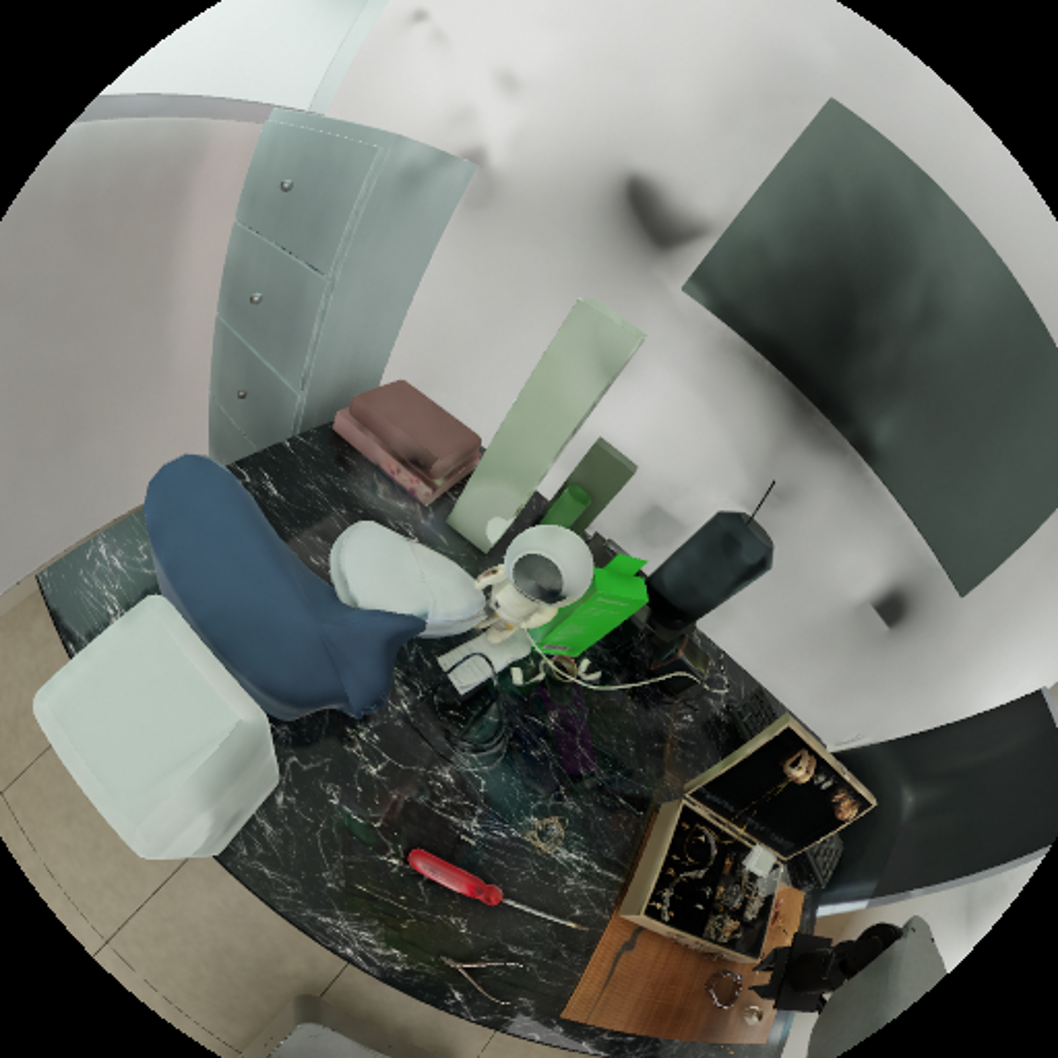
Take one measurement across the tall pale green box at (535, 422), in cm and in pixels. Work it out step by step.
Actual span ≈ 8.3 cm
Opposite edges: (512, 406), (568, 445)
Span in the image = √((568 − 512)² + (445 − 406)²) = 68 px
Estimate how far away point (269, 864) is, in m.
0.24
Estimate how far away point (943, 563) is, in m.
0.43
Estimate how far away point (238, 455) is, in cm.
87.2
